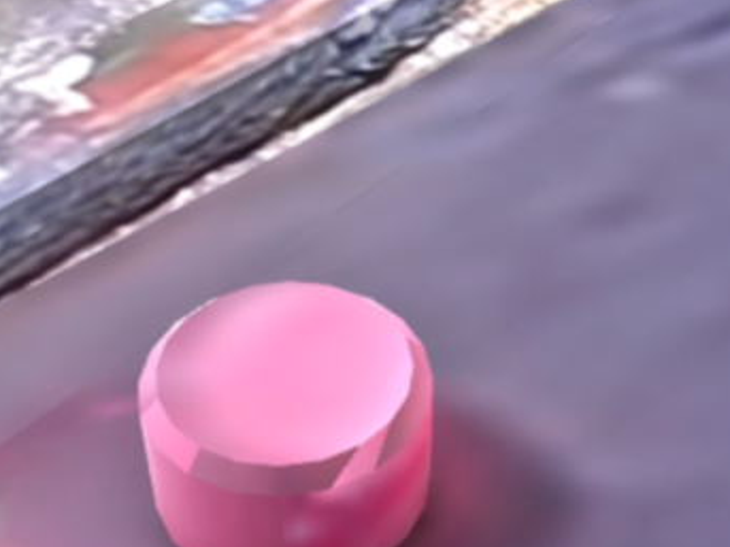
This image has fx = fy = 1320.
**Estimate how far the pink bottle cap located at x=247, y=471 lies from the spot at pixel x=15, y=35 in the physical scene.
(A) 323 centimeters
(B) 49 centimeters
(C) 92 centimeters
(D) 172 centimeters**
D

**Depth reading at the pink bottle cap located at x=247, y=471?
(A) 12 centimeters
(B) 18 centimeters**
A

**What's the distance from my viewpoint to the spot at pixel x=367, y=326?
(A) 38 centimeters
(B) 19 centimeters
(C) 27 centimeters
(D) 14 centimeters**
D

**Is the spot at pixel x=9, y=9 less than 260 centimeters out from the lens?
(A) No
(B) Yes**
B

